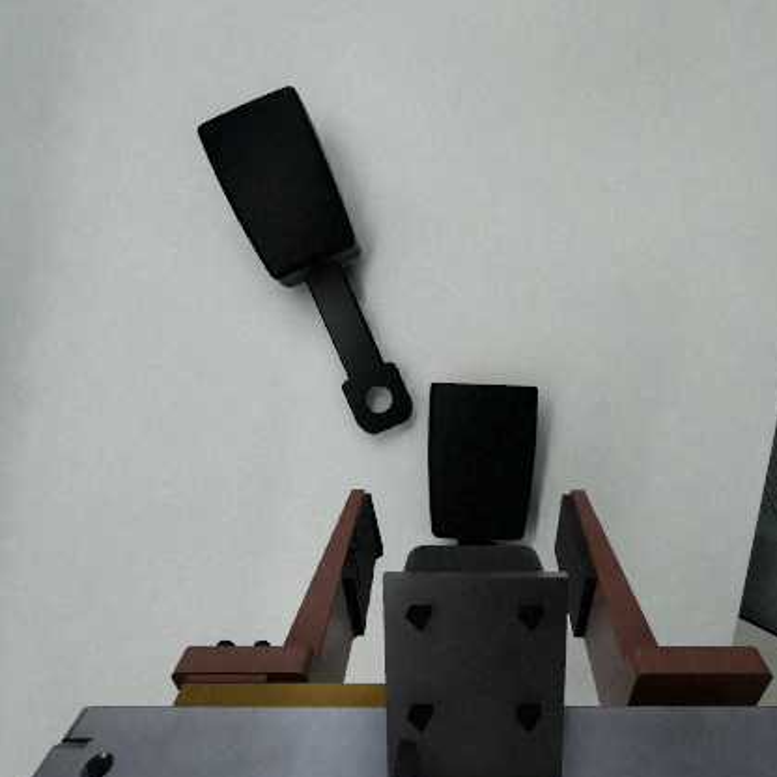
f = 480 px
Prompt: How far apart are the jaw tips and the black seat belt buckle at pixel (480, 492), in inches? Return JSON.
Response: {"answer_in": 2.3}

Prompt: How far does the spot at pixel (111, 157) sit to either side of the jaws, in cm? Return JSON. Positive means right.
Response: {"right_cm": -18.2}

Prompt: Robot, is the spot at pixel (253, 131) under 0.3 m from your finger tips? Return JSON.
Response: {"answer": true}

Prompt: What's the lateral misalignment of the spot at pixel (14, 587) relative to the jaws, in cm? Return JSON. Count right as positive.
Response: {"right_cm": -23.4}

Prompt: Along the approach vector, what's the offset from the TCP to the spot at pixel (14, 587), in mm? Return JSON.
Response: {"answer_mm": 49}

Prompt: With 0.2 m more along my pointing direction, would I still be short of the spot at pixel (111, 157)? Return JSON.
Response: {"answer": false}

